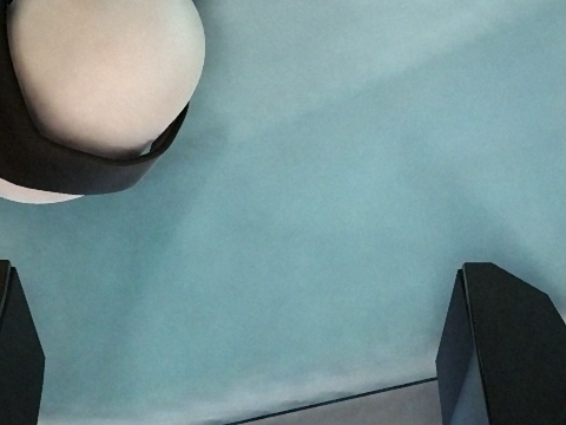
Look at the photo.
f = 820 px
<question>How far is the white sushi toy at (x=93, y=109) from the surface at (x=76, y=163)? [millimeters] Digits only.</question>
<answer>9</answer>
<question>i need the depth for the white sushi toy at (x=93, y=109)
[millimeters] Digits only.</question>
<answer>121</answer>
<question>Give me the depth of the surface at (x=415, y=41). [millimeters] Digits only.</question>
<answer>150</answer>
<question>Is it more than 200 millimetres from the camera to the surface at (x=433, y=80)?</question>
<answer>No.</answer>
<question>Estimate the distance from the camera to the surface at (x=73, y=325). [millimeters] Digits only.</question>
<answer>171</answer>
